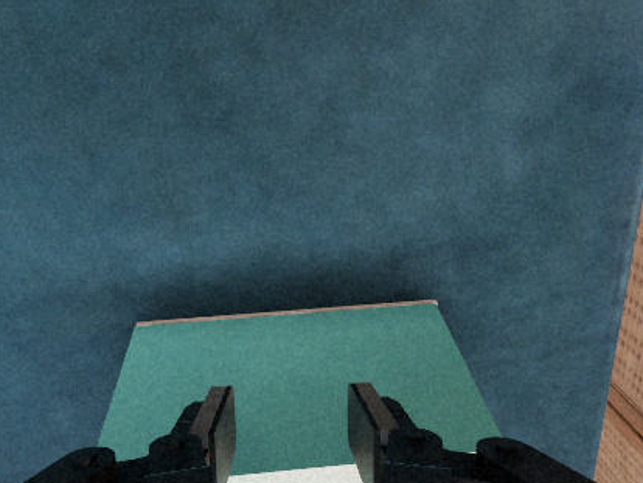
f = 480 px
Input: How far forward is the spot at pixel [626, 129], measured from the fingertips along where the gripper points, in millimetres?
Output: About 93mm, forward only.
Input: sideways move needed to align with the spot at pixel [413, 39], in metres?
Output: Roughly 0.051m right.
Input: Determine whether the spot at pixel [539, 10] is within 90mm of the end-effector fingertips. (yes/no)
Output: no
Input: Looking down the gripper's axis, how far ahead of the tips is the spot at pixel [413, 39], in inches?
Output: 2.7in.
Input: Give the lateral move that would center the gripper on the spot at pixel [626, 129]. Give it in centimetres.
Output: 15.8cm right to line up with the spot at pixel [626, 129].
